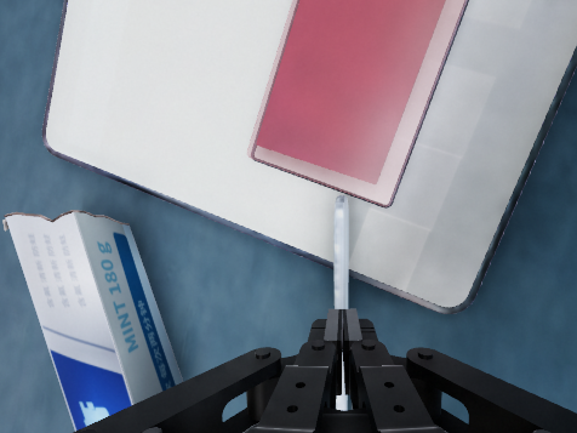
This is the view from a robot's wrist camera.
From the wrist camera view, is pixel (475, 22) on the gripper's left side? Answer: no
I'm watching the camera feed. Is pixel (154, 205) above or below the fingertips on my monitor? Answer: above
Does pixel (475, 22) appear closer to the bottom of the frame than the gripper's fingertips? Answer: no
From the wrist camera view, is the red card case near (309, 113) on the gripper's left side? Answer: yes
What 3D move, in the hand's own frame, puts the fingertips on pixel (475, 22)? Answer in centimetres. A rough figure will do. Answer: right: 6 cm, up: 15 cm and forward: 2 cm
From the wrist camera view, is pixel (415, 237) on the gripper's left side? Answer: no
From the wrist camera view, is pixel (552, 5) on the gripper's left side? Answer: no
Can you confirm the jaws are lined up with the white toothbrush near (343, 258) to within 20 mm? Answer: no
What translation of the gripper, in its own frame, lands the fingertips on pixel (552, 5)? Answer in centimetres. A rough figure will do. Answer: right: 10 cm, up: 15 cm and forward: 2 cm
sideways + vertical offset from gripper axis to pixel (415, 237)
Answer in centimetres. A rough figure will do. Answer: right: 4 cm and up: 4 cm
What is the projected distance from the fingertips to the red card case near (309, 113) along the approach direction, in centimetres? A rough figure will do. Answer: ~3 cm
